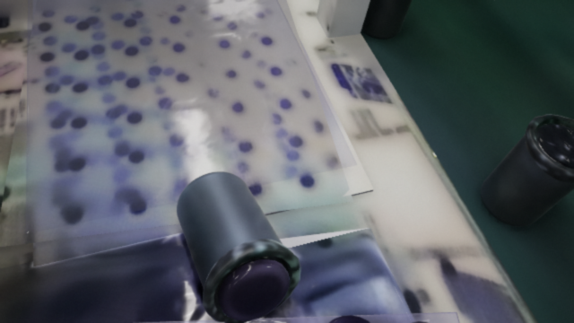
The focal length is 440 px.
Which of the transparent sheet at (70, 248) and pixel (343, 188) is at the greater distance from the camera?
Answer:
pixel (343, 188)
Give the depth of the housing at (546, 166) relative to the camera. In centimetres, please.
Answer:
It's roughly 35.8 cm from the lens.
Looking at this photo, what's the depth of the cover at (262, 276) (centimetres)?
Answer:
Maybe 27.5 cm.
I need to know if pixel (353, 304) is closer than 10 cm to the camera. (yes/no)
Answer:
No.
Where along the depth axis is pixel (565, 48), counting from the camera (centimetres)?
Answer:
It's roughly 60.9 cm from the lens.
